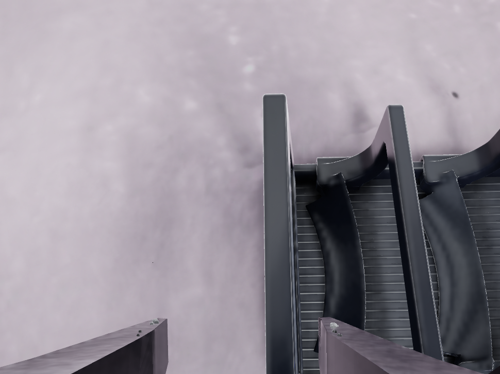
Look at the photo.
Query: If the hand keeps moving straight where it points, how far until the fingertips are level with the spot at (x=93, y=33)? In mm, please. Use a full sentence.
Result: The spot at (x=93, y=33) lies ahead of the gripper tips, along the gripper axis, by 212 mm.
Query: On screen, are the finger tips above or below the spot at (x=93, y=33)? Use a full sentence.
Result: In the image, the finger tips are below the spot at (x=93, y=33).
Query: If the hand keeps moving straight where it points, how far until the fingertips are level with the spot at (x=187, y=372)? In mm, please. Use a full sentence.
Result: The spot at (x=187, y=372) lies ahead of the gripper tips, along the gripper axis, by 111 mm.
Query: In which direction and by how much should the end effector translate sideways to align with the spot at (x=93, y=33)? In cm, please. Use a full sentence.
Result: The left-right offset of the spot at (x=93, y=33) with respect to the end effector is 10.5 cm to the left.
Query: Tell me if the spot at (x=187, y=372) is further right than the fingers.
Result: No
